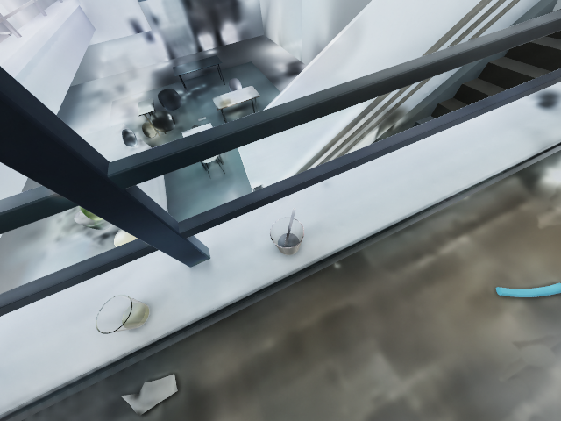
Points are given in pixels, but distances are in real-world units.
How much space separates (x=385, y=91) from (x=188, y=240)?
1.619ft

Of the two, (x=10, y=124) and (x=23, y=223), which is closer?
(x=10, y=124)

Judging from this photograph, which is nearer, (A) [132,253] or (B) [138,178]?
(B) [138,178]

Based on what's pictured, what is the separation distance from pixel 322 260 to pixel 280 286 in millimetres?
137

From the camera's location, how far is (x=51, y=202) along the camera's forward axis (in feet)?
0.798

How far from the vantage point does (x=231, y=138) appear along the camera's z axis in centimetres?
28.0

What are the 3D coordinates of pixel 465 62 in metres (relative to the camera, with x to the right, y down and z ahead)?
(0.355, -0.284, 0.362)

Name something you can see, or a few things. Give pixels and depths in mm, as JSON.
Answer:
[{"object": "light blue strip", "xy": [536, 292], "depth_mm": 497}, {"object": "dark metal railing", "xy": [54, 165], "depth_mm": 214}, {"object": "clear cup", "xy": [289, 239], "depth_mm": 531}, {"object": "crumpled white tissue", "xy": [166, 388], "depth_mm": 458}]

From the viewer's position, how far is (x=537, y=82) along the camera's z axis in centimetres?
56.9

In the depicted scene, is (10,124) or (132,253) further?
(132,253)

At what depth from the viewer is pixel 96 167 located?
23.7 cm

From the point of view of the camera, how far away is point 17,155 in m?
0.194

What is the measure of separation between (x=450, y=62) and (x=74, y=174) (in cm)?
61.8

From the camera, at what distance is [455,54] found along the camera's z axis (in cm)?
33.9

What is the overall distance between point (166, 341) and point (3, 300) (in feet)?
1.005

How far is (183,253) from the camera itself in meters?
0.458

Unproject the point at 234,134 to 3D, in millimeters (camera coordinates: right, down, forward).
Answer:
(-68, -112, 278)

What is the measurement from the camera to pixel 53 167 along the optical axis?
21.5 cm
